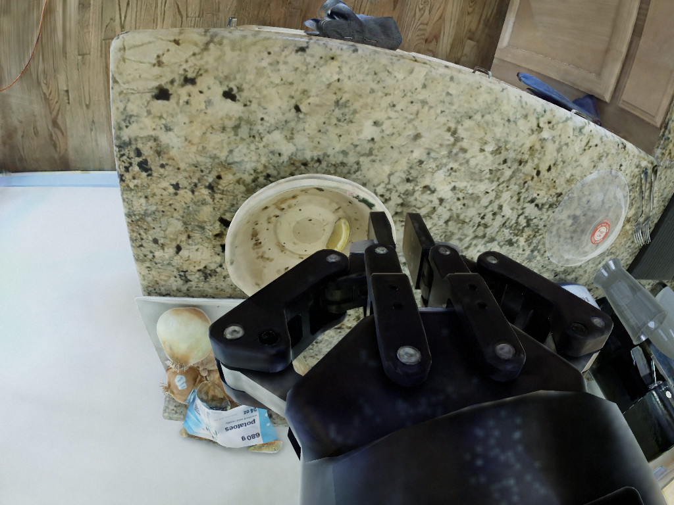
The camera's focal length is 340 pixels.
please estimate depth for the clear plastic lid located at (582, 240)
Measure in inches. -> About 19.5 in from the camera.
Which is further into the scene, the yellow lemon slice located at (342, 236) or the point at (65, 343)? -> My answer is the point at (65, 343).
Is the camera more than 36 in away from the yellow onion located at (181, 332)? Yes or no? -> no
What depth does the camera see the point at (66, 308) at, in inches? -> Maybe 28.3 in.
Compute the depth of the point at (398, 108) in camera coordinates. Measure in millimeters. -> It's roughly 370 mm from the lens.
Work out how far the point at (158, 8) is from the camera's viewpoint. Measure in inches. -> 34.7 in, roughly.
